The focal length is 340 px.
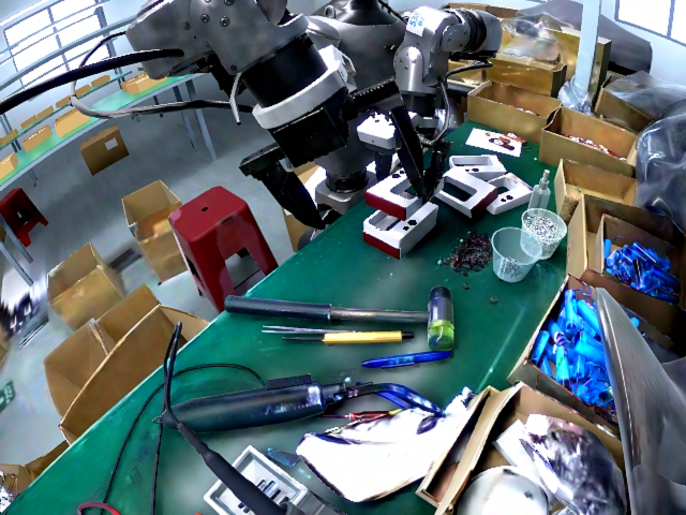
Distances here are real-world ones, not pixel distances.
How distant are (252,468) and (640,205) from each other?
2.147ft

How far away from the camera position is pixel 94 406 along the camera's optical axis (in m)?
0.534

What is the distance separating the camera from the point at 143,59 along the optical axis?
0.133 metres

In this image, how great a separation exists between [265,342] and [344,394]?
0.435ft

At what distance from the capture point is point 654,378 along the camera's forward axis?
0.450 feet

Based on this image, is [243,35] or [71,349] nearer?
[243,35]

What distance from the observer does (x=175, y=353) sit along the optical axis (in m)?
0.247

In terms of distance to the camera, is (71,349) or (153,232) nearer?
(71,349)

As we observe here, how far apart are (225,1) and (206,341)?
14.97 inches

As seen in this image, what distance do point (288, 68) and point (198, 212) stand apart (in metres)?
1.178

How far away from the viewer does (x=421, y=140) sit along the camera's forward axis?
0.338 metres

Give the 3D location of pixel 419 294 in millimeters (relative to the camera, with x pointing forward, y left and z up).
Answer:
(424, -97, -47)

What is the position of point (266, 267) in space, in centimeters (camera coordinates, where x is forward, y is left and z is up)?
(139.3, 31.9, -4.2)

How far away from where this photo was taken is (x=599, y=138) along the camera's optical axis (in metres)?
0.642

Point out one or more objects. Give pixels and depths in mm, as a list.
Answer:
- crumpled film [588, 493]: 175 mm
- black electric screwdriver [243, 411]: 297 mm
- white crumpled sheet [381, 445]: 284 mm
- soldering iron [259, 498]: 201 mm

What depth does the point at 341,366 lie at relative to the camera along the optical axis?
1.197 feet

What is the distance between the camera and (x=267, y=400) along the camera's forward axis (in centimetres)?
30.1

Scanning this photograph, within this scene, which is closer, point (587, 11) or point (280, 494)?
point (280, 494)
